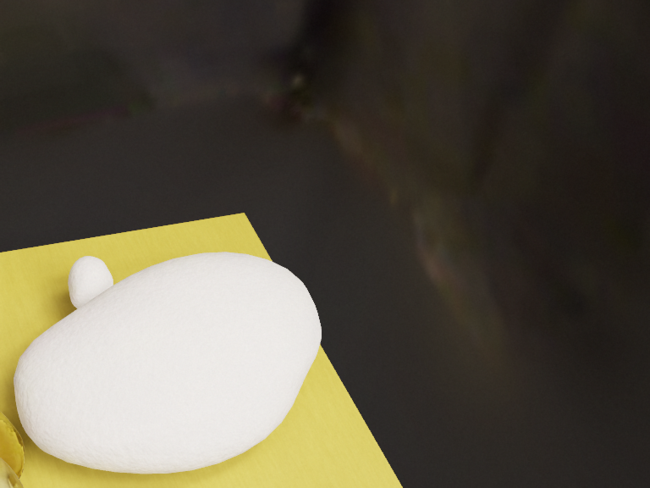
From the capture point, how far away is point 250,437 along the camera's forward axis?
70.4 cm

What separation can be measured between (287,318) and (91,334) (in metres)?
0.15

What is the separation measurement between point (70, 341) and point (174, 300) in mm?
84

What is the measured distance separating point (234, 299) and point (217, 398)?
0.08 metres

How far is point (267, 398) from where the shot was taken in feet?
2.34

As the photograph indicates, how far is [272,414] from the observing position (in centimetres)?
71.6

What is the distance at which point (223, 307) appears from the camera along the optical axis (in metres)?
0.73

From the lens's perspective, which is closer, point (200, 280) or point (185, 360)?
point (185, 360)

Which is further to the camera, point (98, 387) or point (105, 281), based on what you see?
point (105, 281)

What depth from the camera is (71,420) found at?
66.8cm

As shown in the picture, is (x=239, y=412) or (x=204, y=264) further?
(x=204, y=264)

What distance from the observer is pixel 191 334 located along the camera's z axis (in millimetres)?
706

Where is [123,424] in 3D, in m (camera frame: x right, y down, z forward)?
(-0.145, 0.129, 0.668)

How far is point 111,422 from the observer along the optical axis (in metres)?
0.67

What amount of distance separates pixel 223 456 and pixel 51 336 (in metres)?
0.16

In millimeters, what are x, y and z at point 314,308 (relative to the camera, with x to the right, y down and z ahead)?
(-9, 54, 781)

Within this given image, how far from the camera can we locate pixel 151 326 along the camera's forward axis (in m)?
0.70

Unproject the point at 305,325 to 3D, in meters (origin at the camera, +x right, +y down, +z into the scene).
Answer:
(-0.016, 0.066, 0.756)

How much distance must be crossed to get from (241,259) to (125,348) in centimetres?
13.4

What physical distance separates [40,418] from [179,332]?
117mm

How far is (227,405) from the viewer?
694mm
